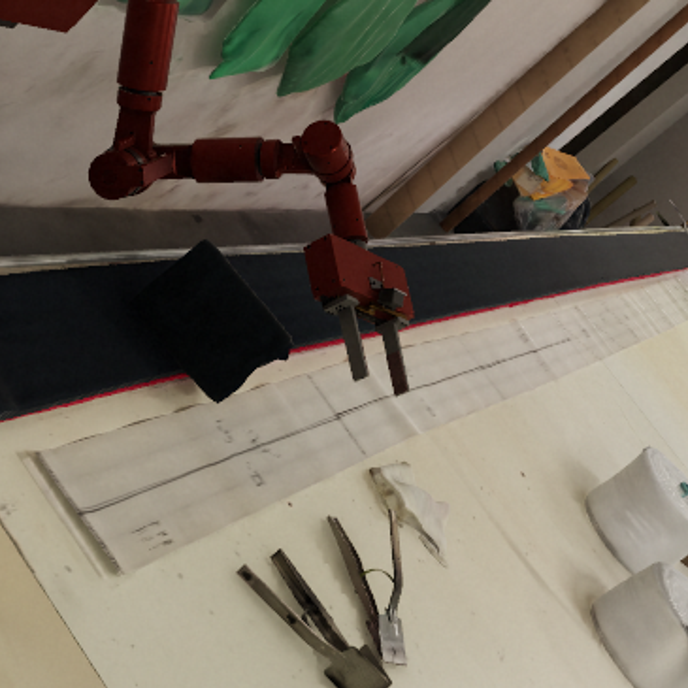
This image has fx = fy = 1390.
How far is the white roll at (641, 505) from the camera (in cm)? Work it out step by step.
Real size ≈ 18.8 cm
Edges: (616, 474), (682, 557)
Size in pixels = √((682 − 616)² + (557 − 474)²) = 106 px
Depth = focal length × real size / size in pixels = 1390 × 18.8 / 106 = 246.5 cm
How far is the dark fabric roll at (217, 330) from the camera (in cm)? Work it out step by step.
Real size ≈ 15.6 cm
Edges: (166, 269), (252, 371)
Size in pixels = √((252 − 166)² + (371 − 269)²) = 133 px
Depth = focal length × real size / size in pixels = 1390 × 15.6 / 133 = 163.0 cm
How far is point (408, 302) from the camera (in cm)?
179.6
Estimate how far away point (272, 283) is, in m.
2.090
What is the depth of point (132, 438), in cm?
157.2
